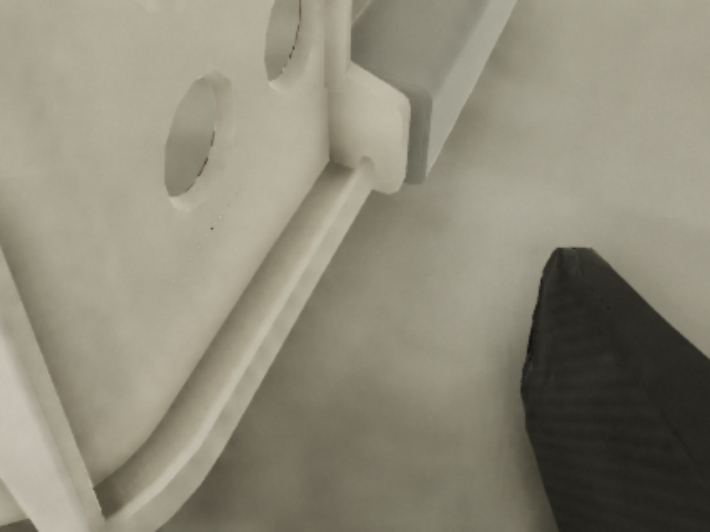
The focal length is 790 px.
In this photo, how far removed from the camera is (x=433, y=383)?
10.9 cm

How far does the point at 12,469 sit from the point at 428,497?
2.54 inches

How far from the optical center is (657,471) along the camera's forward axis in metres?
0.063

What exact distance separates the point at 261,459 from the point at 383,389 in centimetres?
1.9

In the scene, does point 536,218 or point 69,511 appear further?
point 536,218

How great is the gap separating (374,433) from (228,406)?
0.156 feet

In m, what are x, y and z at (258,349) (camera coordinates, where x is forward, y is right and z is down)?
(0.065, -0.008, 0.007)

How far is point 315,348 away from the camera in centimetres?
11.2

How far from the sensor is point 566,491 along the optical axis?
0.084m

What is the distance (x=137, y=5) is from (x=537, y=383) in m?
0.065

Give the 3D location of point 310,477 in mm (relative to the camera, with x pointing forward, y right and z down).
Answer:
(104, -6, 28)

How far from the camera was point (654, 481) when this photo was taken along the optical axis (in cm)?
6.4

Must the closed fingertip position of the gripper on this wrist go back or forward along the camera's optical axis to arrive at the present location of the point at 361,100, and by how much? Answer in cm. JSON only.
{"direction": "back", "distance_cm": 2.2}

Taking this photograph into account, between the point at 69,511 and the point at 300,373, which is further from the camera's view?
the point at 300,373

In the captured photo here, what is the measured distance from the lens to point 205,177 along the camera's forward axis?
0.059 metres

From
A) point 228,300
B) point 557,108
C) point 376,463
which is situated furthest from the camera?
point 557,108

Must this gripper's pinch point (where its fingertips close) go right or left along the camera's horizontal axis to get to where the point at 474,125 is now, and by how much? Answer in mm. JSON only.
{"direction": "right", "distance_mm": 23}

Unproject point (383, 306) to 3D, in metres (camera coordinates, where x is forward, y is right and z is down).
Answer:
(0.114, 0.004, 0.006)

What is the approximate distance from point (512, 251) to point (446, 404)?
2.6 centimetres

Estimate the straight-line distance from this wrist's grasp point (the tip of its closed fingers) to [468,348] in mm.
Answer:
25

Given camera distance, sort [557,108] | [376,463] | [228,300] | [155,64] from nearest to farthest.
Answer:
[155,64], [228,300], [376,463], [557,108]

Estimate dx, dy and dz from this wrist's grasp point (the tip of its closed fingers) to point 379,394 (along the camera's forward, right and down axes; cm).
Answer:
(1.2, 0.7, 0.9)

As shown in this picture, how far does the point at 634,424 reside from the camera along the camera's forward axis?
0.222 feet

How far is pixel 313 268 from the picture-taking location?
0.071m

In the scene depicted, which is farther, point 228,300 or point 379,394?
point 379,394

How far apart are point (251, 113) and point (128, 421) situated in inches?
0.99

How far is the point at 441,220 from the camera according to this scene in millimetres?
121
